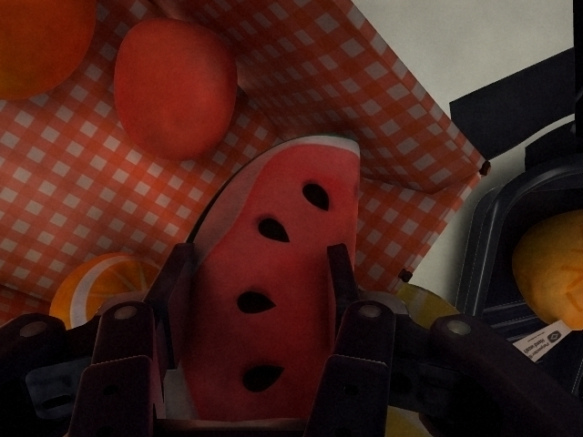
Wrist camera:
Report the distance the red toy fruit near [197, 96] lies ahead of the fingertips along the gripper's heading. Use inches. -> 0.6
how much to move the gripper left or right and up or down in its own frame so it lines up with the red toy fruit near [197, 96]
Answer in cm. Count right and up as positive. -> -2.1, 5.3
